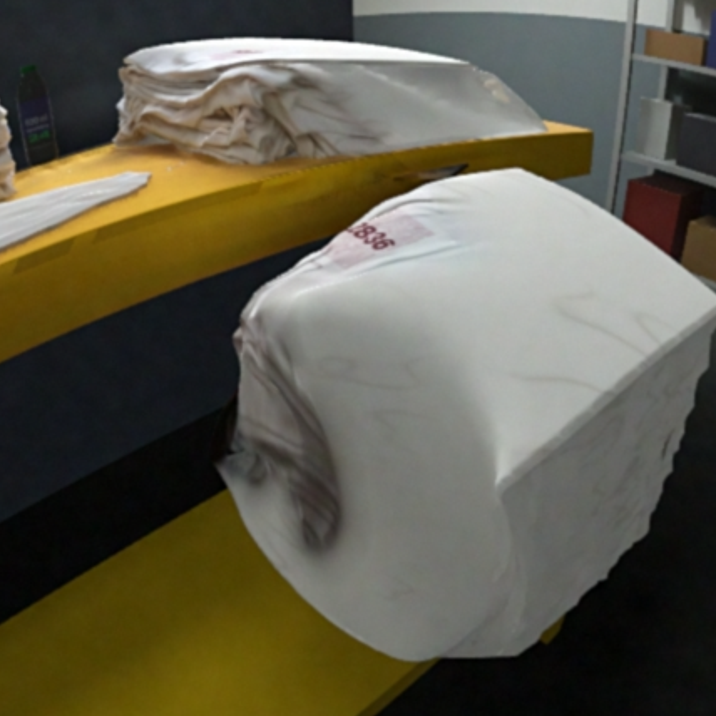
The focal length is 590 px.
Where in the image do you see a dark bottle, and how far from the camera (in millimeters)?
[46, 149], 997 millimeters

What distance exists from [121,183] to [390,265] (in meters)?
0.40

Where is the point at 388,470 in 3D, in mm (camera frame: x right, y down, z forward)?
(22, 82, 425)

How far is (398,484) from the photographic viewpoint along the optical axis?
426mm

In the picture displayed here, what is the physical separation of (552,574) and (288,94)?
61.7cm

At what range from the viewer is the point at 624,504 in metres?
0.48

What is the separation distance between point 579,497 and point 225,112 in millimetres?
665

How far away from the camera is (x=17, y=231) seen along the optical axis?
0.55 m

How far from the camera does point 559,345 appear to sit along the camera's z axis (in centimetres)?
37.7

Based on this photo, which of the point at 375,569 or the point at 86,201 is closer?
the point at 375,569

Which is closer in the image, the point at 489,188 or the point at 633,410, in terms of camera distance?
the point at 633,410

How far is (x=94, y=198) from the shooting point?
0.63 metres

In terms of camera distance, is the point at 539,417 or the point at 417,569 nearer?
the point at 539,417

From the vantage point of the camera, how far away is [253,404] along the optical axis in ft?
1.98

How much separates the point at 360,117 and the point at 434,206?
0.877 feet

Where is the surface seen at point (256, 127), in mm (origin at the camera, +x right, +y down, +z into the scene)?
(-129, -292, 705)

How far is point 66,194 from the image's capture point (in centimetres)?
67.4

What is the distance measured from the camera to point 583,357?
1.210 feet
